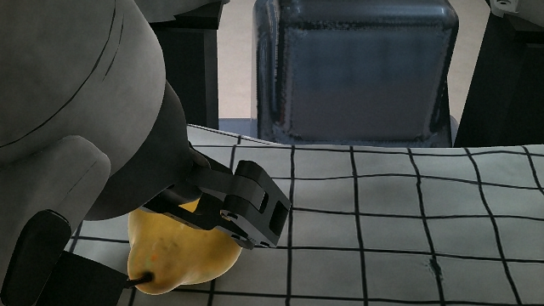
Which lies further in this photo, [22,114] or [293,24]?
[293,24]

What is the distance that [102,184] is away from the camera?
0.658 ft

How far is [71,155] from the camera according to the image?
0.179 meters

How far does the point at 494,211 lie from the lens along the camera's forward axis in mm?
436

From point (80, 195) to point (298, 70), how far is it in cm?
51.2

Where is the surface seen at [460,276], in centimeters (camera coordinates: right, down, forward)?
(12.2, 8.0, 38.9)

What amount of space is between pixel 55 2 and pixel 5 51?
19mm

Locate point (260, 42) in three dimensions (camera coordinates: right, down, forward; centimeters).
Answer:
(-1.5, -14.3, 77.5)

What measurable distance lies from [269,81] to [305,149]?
0.929 feet

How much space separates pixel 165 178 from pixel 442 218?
249mm

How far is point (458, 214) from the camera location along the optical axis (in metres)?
0.434

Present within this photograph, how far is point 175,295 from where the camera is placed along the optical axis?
1.214ft

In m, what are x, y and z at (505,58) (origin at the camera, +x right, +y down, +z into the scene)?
(0.284, -0.115, 0.729)

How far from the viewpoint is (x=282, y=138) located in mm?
745

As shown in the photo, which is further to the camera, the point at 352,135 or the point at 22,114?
the point at 352,135

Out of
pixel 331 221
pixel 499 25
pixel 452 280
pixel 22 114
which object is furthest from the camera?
pixel 499 25

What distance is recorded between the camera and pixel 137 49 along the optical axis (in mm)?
193

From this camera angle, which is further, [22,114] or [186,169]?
[186,169]

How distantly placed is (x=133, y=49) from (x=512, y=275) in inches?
12.07

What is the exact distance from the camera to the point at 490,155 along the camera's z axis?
48.8 cm

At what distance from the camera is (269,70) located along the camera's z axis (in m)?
0.761

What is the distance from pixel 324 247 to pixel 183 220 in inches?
5.37

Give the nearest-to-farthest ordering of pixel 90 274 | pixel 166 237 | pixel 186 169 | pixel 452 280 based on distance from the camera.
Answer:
pixel 90 274 → pixel 186 169 → pixel 166 237 → pixel 452 280
